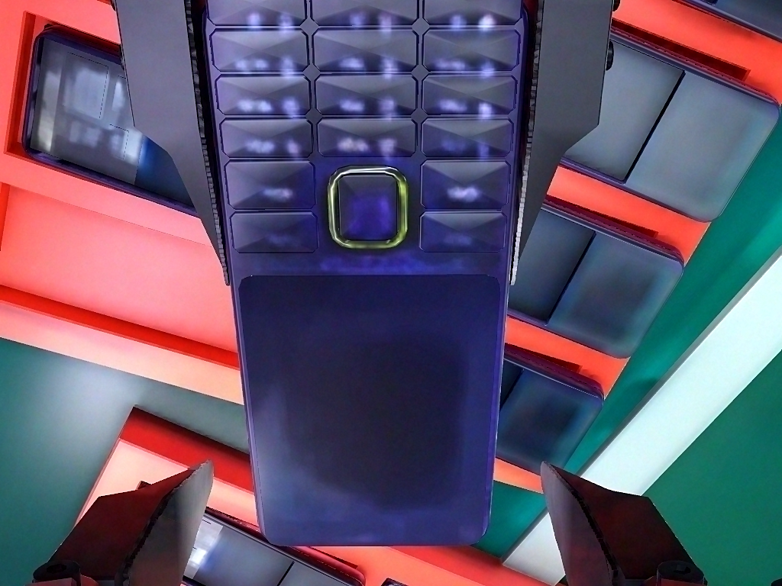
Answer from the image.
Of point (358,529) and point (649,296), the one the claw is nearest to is point (358,529).
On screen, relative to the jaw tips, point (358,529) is lower.
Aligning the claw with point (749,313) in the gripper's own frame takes 168 mm right and 16 mm down.
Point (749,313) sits 279 mm from the gripper's fingertips.
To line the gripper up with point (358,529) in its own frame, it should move 5 mm left and 22 mm down.
